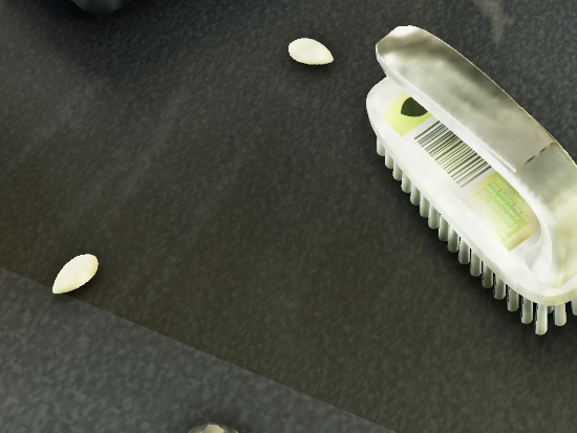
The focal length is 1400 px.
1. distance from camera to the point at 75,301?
484 millimetres
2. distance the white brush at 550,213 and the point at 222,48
179 millimetres
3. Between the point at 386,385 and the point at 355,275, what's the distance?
43 millimetres
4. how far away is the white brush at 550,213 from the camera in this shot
404 millimetres
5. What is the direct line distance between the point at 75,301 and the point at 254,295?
63 millimetres
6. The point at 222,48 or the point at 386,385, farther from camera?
the point at 222,48
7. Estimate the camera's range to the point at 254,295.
474 millimetres
